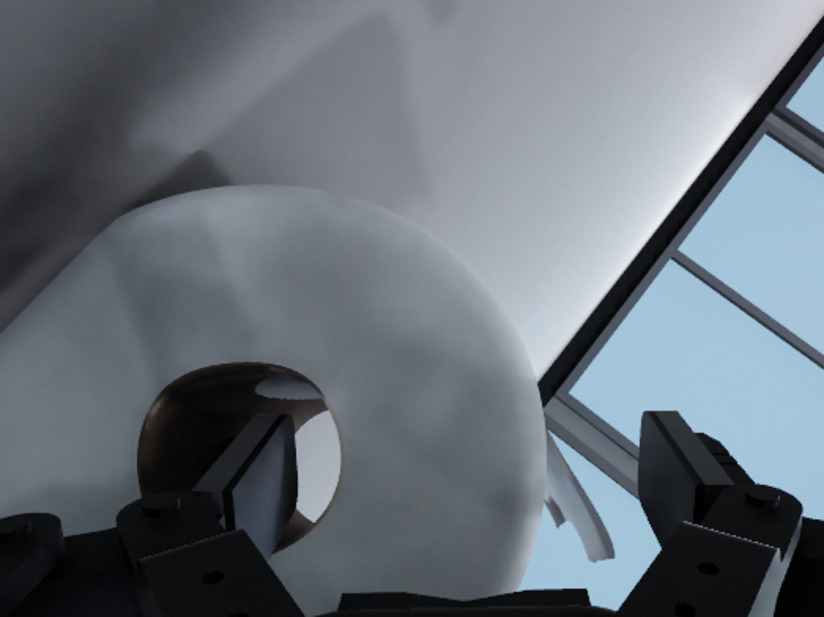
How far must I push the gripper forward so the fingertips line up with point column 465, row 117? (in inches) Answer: 5.8 inches.
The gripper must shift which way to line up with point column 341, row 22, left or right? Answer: Left.
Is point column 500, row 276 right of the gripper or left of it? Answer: Right.
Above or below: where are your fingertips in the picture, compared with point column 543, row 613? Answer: Above.
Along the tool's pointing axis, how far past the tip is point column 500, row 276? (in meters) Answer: 0.430 meters.
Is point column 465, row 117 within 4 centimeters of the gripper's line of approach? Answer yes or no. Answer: No.
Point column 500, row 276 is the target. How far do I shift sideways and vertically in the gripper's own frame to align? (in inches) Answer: 0.9 inches to the right; 1.5 inches down.
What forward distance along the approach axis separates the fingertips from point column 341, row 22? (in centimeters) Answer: 4.0 centimeters.
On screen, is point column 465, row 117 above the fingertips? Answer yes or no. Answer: Yes.
